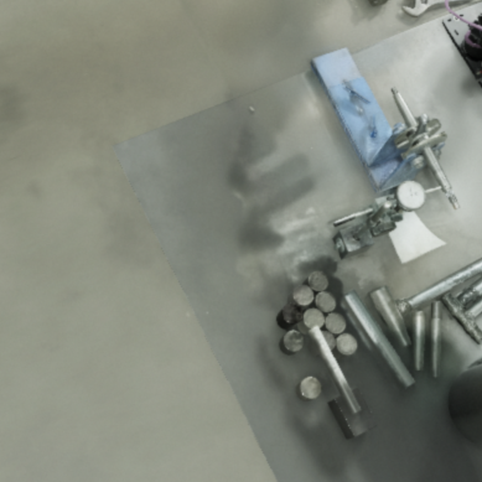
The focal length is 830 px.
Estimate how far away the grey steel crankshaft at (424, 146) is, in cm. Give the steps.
Real size ≈ 27.6 cm
Opposite edges: (392, 88), (458, 208)
Size in pixels = √((458 − 392)² + (208 − 88)²) = 137 px
Depth = focal length × real size ÷ size in pixels = 830 × 27.6 ÷ 137 = 167.2 cm
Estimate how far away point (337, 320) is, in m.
1.64
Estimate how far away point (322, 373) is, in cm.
165.1
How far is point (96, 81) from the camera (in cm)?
179.7
